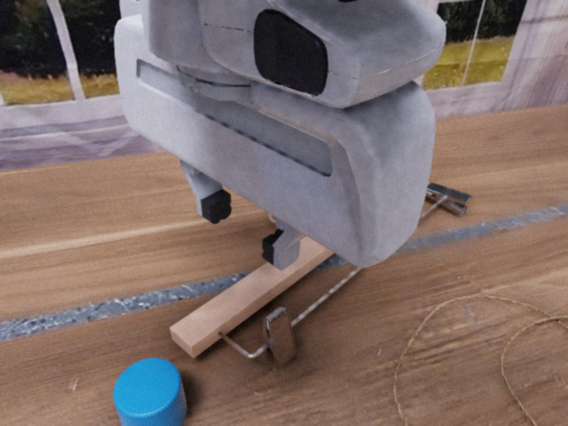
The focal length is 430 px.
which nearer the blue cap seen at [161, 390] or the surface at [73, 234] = blue cap seen at [161, 390]
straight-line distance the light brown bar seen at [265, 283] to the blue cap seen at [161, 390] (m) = 0.122
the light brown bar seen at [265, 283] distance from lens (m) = 0.359
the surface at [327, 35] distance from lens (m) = 0.133
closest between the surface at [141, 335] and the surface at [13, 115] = surface at [141, 335]
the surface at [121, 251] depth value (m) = 0.416
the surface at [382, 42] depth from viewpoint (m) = 0.138
